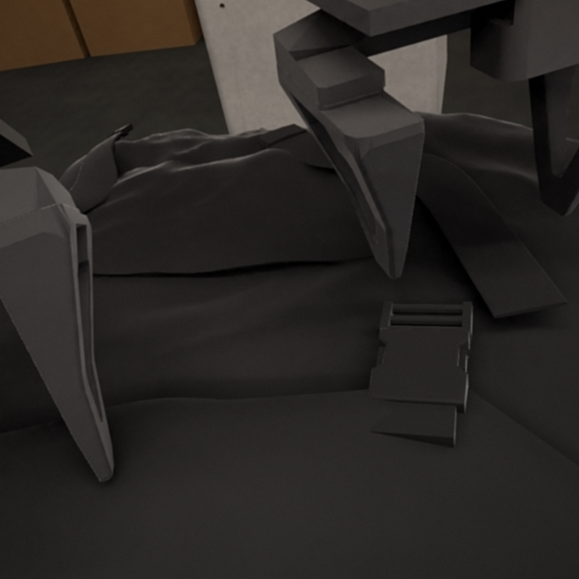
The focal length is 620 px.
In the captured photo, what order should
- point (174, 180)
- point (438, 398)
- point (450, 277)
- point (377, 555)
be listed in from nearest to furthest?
point (377, 555) < point (438, 398) < point (450, 277) < point (174, 180)

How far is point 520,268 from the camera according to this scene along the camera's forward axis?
240mm

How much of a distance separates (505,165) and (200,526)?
243 mm

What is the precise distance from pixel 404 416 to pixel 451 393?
0.016m

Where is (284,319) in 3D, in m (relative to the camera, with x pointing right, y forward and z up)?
(-0.002, 0.252, -0.012)

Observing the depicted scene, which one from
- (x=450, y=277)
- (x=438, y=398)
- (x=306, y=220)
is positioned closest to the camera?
(x=438, y=398)

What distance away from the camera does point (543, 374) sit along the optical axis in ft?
0.724

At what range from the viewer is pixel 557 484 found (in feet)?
0.560

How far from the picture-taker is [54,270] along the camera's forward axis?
0.467 feet

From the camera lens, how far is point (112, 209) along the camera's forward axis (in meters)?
0.337

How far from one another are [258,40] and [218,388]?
344 mm

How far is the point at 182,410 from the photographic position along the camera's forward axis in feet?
0.629

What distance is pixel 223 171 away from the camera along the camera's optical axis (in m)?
0.346

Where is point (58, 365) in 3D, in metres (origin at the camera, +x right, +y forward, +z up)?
(-0.058, 0.153, -0.019)

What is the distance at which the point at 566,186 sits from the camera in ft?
0.763

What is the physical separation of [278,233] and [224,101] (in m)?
0.268

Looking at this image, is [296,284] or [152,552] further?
[296,284]

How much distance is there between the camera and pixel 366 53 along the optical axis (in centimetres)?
19.6

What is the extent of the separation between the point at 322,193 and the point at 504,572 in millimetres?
208

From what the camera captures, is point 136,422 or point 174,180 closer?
point 136,422

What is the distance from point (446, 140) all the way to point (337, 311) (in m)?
0.141

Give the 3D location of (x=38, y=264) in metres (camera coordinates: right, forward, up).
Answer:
(-0.057, 0.141, 0.006)
